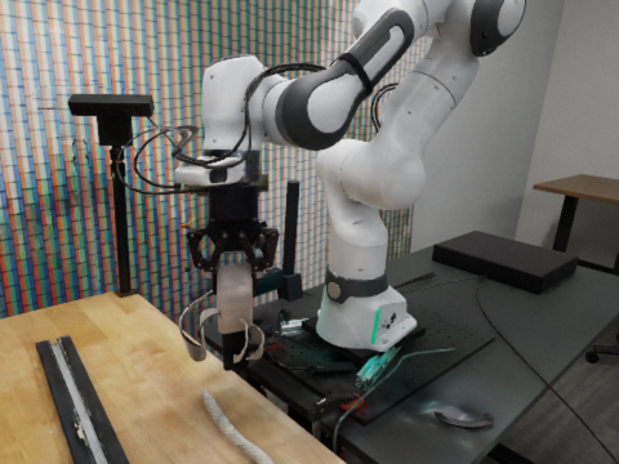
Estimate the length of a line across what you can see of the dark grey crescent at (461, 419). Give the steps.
Real span ≈ 8.9 cm
Edges: (438, 419), (493, 421)
Apparent span = √((493 - 438)² + (421 - 419)²) = 55 px
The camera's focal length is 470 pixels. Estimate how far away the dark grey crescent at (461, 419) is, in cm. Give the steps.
Depth = focal length · real span / apparent span = 470 · 8.9 / 55 = 76.1 cm
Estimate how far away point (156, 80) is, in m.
1.494
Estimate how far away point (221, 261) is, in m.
1.798
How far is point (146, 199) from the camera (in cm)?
154.8
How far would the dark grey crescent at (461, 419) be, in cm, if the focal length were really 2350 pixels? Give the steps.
Depth = focal length · real span / apparent span = 2350 · 8.9 / 55 = 380.3 cm
